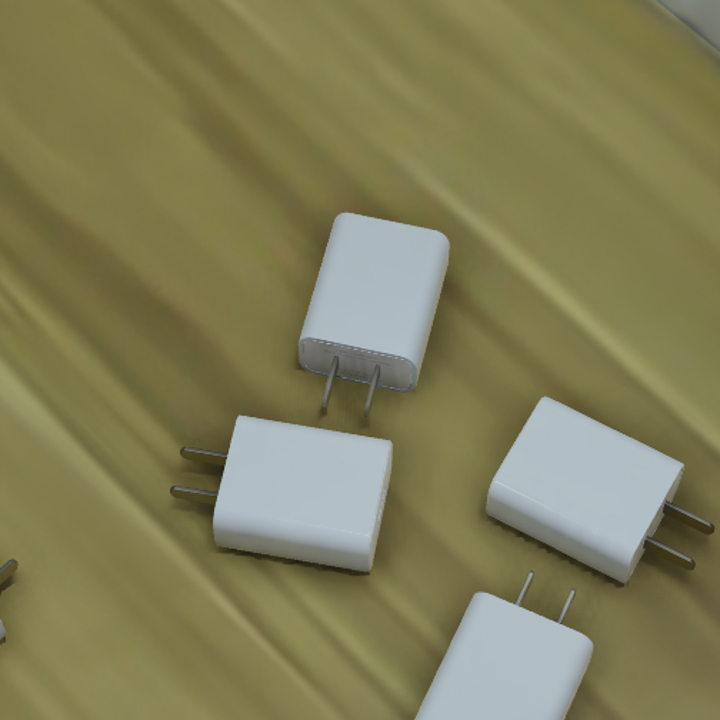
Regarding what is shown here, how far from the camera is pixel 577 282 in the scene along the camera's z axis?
0.68 m

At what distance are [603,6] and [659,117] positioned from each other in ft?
0.16

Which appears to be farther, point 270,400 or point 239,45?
point 239,45

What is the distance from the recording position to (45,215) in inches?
27.33

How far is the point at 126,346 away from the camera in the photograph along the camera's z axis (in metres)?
0.67

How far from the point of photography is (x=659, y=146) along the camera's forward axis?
2.315ft

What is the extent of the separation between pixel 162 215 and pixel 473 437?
0.12m

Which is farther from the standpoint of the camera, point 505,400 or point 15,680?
point 505,400

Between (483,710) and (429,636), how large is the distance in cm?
4.0

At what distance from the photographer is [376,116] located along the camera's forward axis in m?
0.71

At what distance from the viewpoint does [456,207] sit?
69.5 centimetres

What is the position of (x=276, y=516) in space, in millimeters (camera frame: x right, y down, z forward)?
(-24, 44, 618)

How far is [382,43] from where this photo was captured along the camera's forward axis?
0.73 m

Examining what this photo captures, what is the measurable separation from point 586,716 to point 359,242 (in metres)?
0.16

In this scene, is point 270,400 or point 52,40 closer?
point 270,400

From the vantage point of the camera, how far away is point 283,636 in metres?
0.62

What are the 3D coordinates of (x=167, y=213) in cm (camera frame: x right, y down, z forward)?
(-6.1, -4.7, 69.4)

